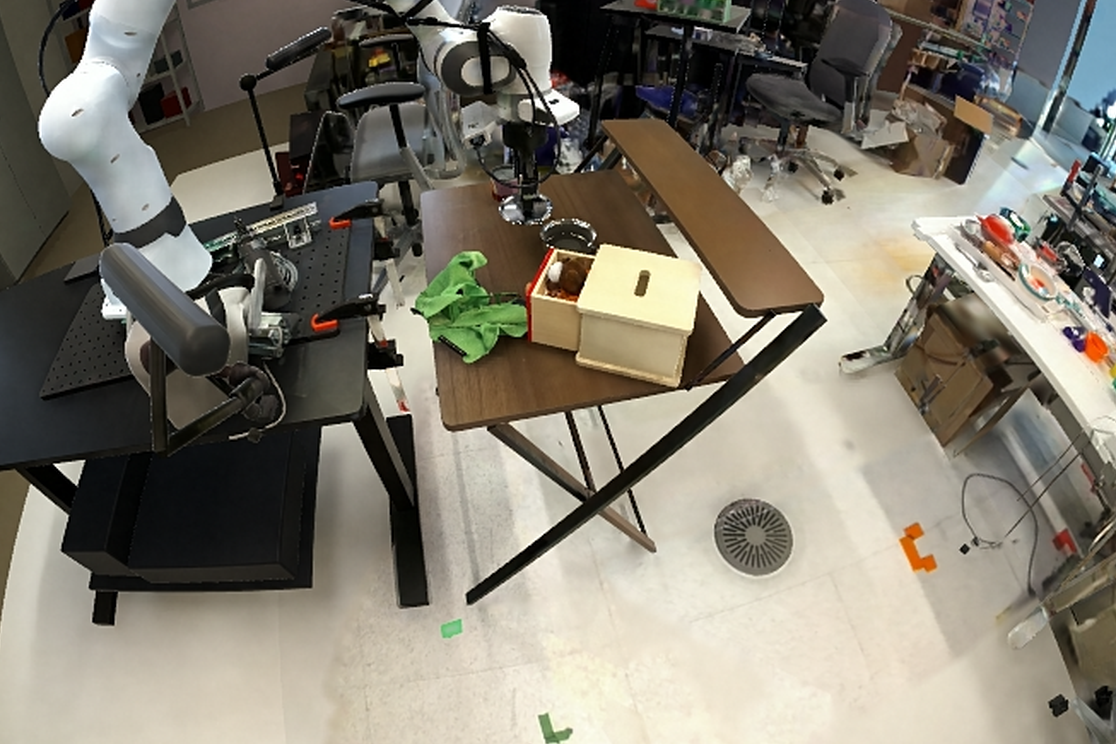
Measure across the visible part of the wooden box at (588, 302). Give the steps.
Real size ~ 23.2 cm
Edge pixels: (524, 287), (693, 327)
Size in the image = sqrt((693 - 524)**2 + (327 - 287)**2) = 174 px
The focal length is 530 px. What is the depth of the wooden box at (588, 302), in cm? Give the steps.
Distance from the camera = focal length * real size / size in the image = 530 * 23.2 / 174 = 70.7 cm
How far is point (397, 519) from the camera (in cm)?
131.9
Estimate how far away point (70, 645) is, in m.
0.992
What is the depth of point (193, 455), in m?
1.150
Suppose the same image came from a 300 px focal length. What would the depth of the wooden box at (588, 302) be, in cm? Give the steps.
Distance from the camera = focal length * real size / size in the image = 300 * 23.2 / 174 = 40.0 cm
